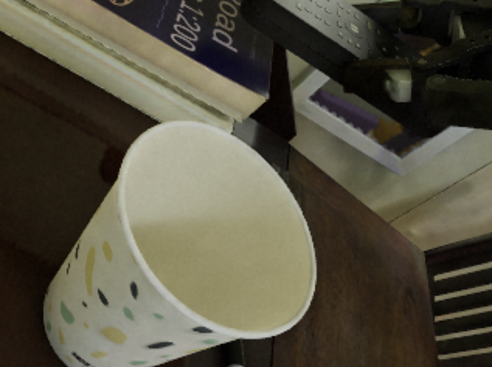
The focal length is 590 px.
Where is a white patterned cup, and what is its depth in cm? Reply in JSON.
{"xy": [145, 299], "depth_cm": 20.2}
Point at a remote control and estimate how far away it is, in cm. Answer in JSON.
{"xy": [264, 0], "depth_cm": 34.9}
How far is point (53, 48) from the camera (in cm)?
37.4
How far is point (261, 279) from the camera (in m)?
0.254
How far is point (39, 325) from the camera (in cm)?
27.6
